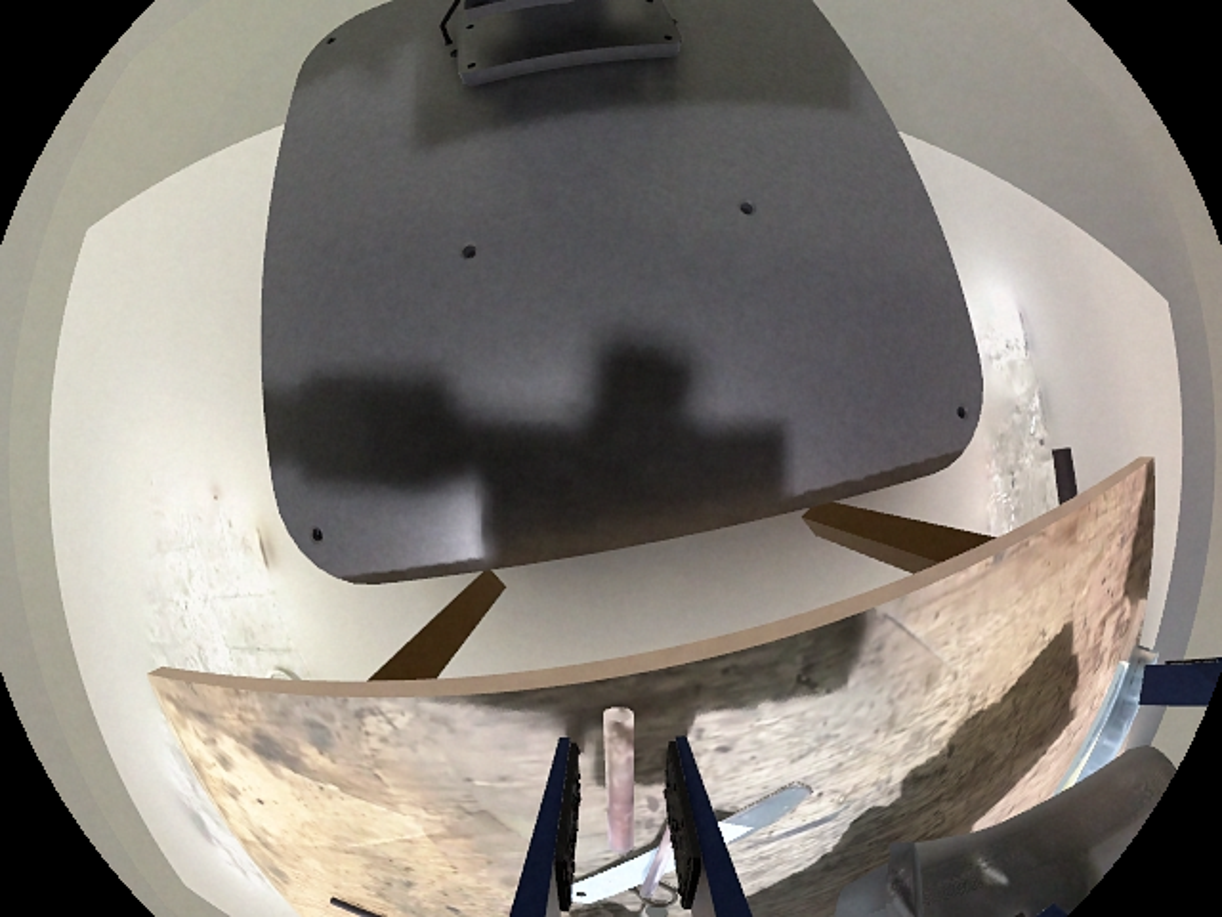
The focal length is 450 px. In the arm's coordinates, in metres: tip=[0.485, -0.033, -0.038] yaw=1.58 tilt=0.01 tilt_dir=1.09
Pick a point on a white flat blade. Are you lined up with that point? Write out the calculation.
White flat blade: pixel (594, 887)
Where the gripper would land: (622, 754)
Error right in the picture ≈ -0.011 m
Error up in the picture ≈ -0.093 m
Picture right, in the arm's axes = (cos(yaw), sin(yaw)) = (cos(1.58), sin(1.58)) = (-0.009, 1.000)
Picture up, in the arm's axes = (-sin(yaw), cos(yaw)) = (-1.000, -0.009)
Move = error right × picture right + error up × picture up = -0.011 × (-0.009, 1.000) + (-0.093) × (-1.000, -0.009) = (0.093, -0.010) m
Goal = tip + move = (0.485, -0.033) + (0.093, -0.010) = (0.578, -0.043) m
Distance to move = √(0.093² + (-0.010)²) = 0.094 m
Lined up (within 0.02 m)? 0.094 ≥ 0.02, so no
